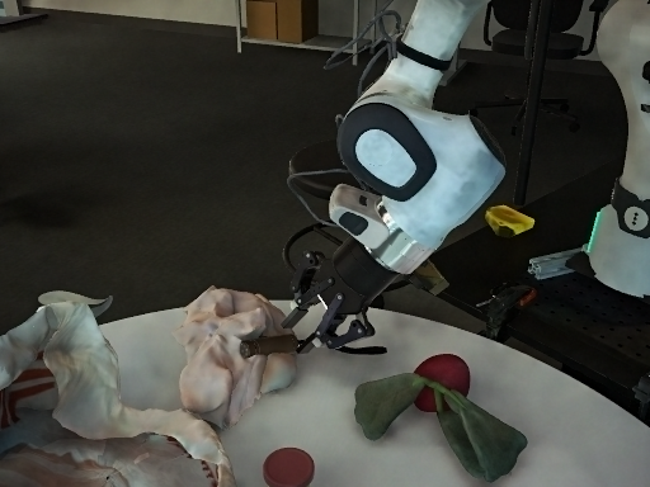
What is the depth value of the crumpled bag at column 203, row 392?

76.2 centimetres

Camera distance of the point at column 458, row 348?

91.0 centimetres

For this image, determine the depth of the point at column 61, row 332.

71.4 centimetres

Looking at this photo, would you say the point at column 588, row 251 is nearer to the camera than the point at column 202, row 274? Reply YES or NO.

YES

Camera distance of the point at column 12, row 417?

78.6 centimetres

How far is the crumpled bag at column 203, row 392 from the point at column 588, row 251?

62.6 centimetres

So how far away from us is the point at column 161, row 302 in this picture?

233.8 centimetres

